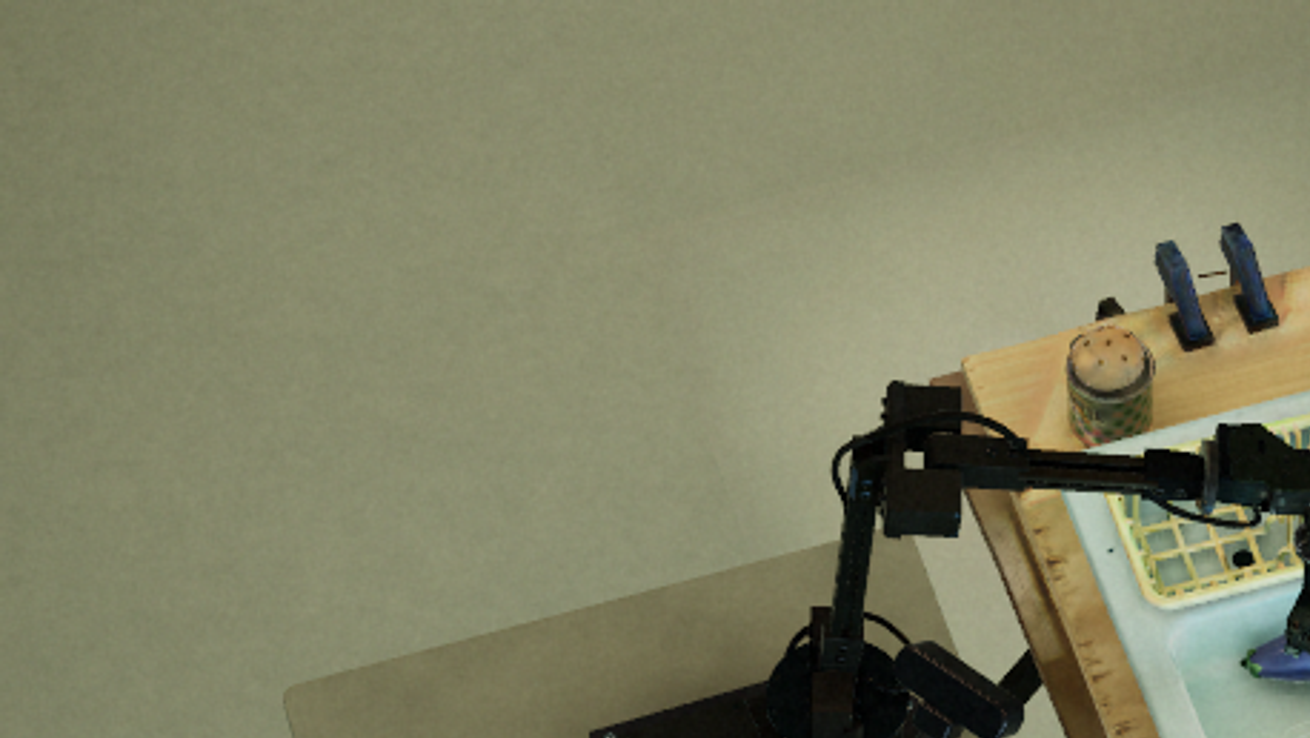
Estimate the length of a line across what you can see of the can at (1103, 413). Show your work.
True size ≈ 6.2 cm
Opposite edges: (1067, 413), (1152, 413)
Size in the image = 1152 - 1067 = 85 px
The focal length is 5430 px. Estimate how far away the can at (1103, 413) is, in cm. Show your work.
Depth = focal length * true size / size in the image = 5430 * 6.2 / 85 = 396.1 cm
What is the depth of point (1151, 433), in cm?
386.2
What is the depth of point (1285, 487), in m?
3.531
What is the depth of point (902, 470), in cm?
350.8
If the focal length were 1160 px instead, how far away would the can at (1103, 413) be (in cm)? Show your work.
Depth = focal length * true size / size in the image = 1160 * 6.2 / 85 = 84.6 cm
